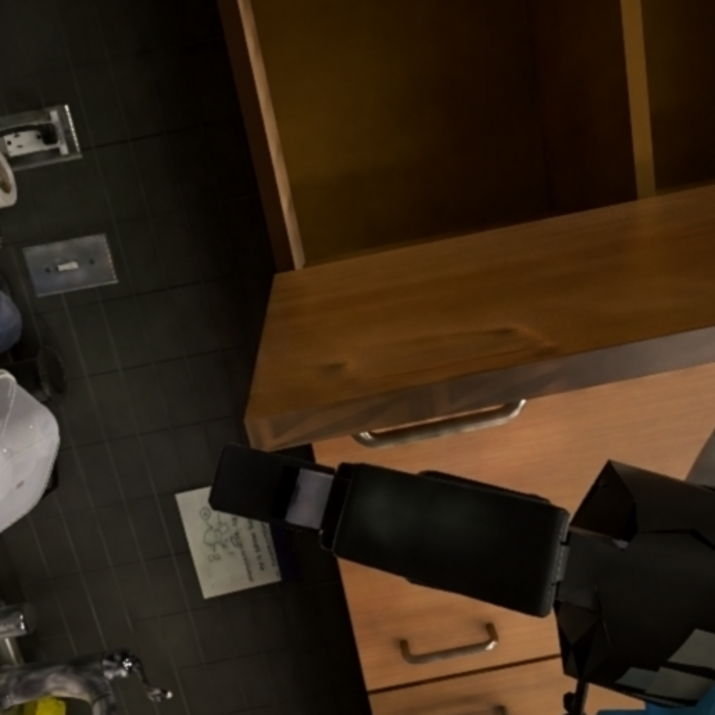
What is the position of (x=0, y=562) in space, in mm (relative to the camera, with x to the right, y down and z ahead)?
(-522, 300, 980)

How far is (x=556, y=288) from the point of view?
43.4cm

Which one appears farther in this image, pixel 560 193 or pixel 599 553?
pixel 560 193

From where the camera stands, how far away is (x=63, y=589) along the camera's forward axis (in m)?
1.024

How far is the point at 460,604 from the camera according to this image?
73.2 centimetres

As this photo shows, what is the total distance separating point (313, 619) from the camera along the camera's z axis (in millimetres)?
1055

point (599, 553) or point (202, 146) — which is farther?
point (202, 146)

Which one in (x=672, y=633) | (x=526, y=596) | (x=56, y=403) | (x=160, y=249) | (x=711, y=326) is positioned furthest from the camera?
(x=160, y=249)

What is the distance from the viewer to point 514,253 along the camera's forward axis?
0.544 metres

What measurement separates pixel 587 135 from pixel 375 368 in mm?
535

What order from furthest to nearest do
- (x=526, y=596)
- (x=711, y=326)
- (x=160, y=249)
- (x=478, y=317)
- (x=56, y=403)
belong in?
1. (x=160, y=249)
2. (x=56, y=403)
3. (x=478, y=317)
4. (x=711, y=326)
5. (x=526, y=596)

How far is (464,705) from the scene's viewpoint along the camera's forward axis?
2.483 feet

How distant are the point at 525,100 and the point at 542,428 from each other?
46.1 cm

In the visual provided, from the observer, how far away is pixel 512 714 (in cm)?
76.2

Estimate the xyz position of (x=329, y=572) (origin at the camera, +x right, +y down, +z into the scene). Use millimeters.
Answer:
(-43, 333, 1039)

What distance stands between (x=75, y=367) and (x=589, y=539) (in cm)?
89.7

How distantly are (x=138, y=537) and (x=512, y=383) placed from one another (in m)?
0.836

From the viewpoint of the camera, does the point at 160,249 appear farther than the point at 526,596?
Yes

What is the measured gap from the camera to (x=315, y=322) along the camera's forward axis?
1.519ft

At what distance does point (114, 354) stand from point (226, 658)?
1.679ft

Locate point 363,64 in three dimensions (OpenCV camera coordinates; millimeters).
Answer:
(7, -373, 892)

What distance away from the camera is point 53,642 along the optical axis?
1.041m

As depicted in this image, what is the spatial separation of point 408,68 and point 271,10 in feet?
0.609
